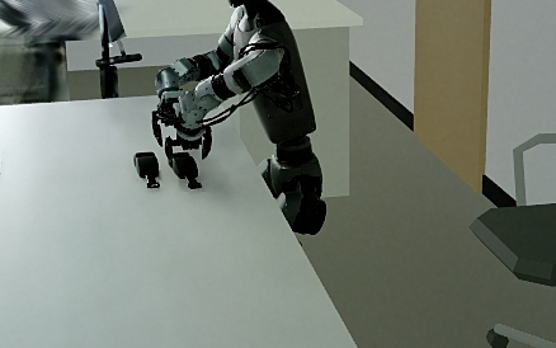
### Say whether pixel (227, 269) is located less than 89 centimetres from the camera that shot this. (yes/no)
no

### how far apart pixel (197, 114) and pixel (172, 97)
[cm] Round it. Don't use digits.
twenty-six centimetres

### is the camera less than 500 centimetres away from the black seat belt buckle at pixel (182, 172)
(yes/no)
yes

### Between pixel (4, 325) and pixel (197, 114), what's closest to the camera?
pixel (4, 325)

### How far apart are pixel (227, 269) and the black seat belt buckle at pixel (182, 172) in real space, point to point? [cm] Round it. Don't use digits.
fifty-five centimetres

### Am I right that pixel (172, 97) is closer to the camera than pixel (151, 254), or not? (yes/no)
no

